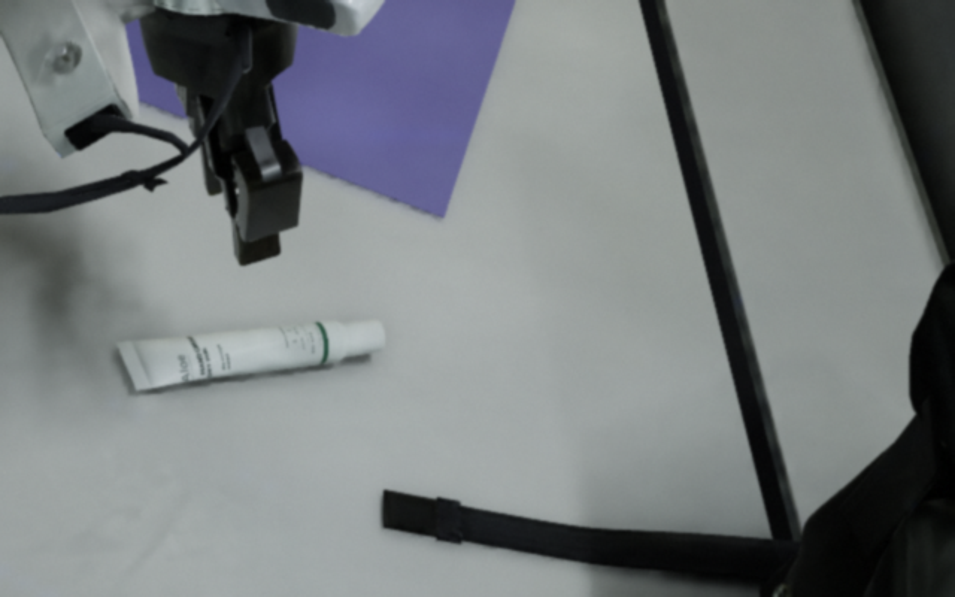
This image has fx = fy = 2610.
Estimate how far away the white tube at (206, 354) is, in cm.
138.9
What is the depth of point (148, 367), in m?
1.32
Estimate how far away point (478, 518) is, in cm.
132.6
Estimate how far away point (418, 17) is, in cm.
162.8
